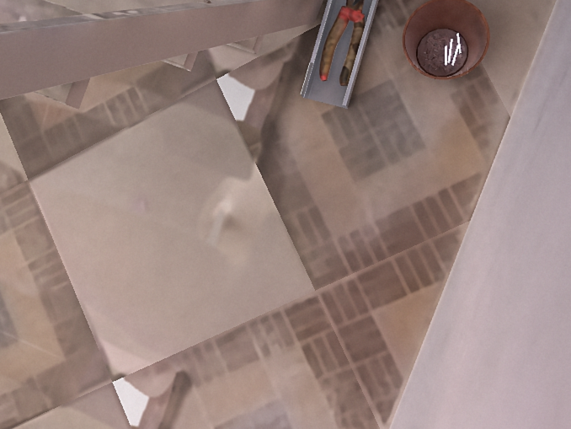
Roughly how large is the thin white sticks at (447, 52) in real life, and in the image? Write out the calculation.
Actual span ≈ 7.6 cm
Opposite edges: (417, 52), (466, 52)
Span in pixels = 466 − 417 = 49 px
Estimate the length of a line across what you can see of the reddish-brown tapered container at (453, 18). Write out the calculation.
Actual span ≈ 12.5 cm
Opposite edges: (402, 38), (490, 38)
Span in pixels = 490 − 402 = 88 px
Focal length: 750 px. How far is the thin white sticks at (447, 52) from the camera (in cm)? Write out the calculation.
Depth = focal length × actual span / span in pixels = 750 × 7.6 / 49 = 116.3 cm
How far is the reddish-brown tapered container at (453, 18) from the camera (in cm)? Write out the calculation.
Depth = focal length × actual span / span in pixels = 750 × 12.5 / 88 = 106.5 cm
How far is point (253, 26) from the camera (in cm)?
100.6
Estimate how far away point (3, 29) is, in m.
0.545
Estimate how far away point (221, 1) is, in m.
0.907
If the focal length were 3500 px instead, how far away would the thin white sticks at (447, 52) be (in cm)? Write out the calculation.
Depth = focal length × actual span / span in pixels = 3500 × 7.6 / 49 = 542.9 cm
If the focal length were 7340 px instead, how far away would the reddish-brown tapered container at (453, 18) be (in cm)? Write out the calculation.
Depth = focal length × actual span / span in pixels = 7340 × 12.5 / 88 = 1042.6 cm
